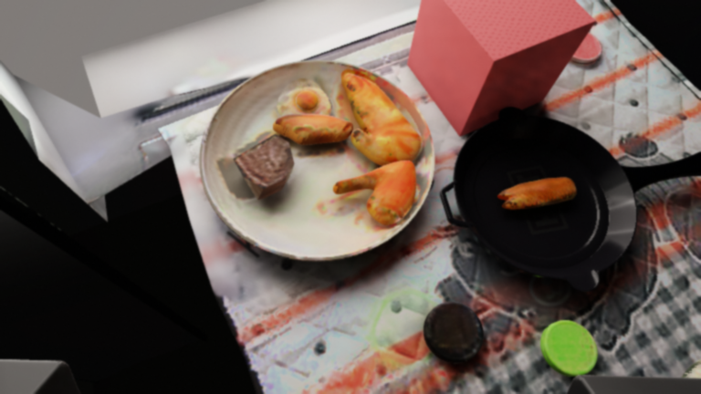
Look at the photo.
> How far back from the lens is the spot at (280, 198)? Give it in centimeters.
38 cm.
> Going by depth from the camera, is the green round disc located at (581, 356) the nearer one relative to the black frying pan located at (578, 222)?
Yes.
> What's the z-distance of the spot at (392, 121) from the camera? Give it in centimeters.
39 cm.
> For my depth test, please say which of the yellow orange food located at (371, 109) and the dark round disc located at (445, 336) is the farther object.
The yellow orange food.
